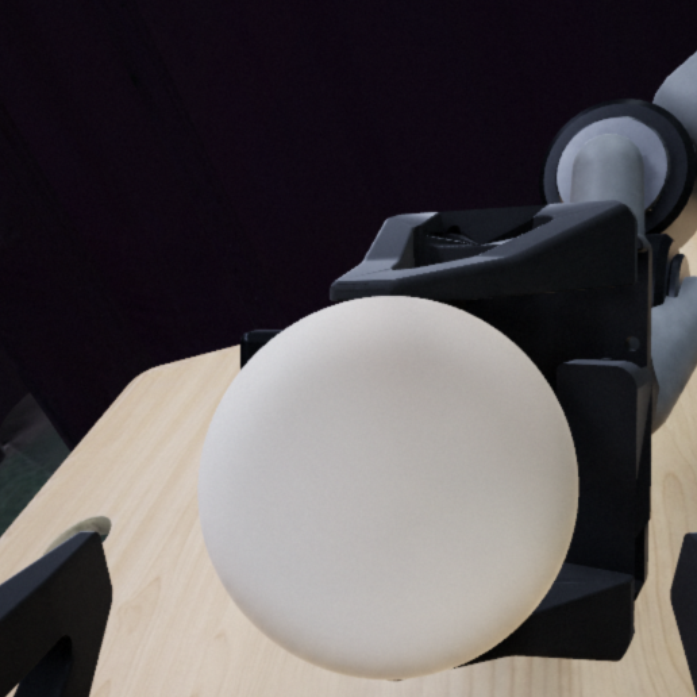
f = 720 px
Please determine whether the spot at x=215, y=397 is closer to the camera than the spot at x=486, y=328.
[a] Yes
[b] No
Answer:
b
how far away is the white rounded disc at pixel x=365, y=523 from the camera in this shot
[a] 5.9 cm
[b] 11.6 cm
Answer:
b
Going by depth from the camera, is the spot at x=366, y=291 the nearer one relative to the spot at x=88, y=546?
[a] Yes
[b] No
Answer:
b
